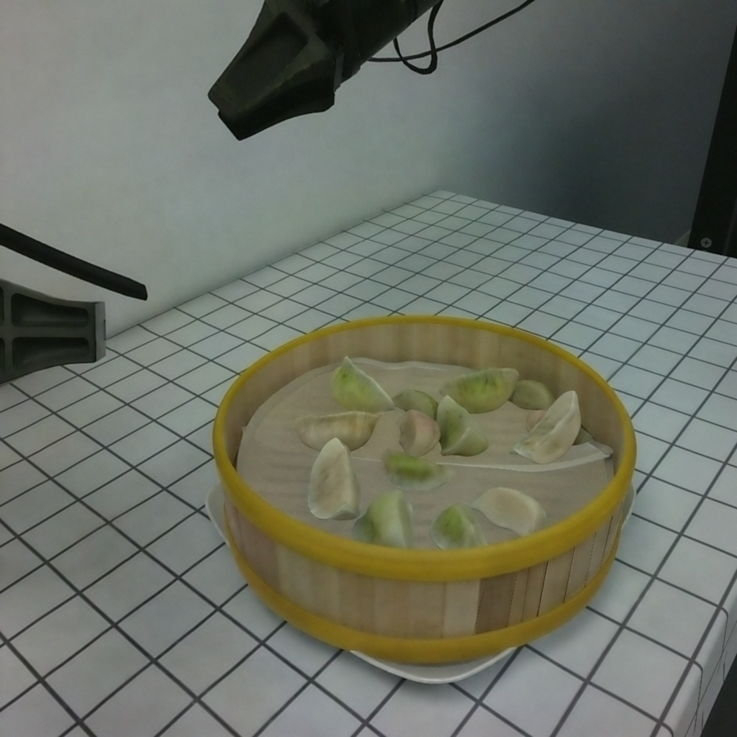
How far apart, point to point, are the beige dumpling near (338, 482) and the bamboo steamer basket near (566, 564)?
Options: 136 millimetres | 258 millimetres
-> 136 millimetres
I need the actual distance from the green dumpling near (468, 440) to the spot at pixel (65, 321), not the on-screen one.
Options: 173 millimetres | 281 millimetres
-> 281 millimetres
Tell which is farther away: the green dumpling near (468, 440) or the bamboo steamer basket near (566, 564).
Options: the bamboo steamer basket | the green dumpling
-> the green dumpling
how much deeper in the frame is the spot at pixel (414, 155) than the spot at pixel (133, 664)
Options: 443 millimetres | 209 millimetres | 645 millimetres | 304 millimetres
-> 645 millimetres
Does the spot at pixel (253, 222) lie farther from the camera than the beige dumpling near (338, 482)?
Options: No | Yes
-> Yes
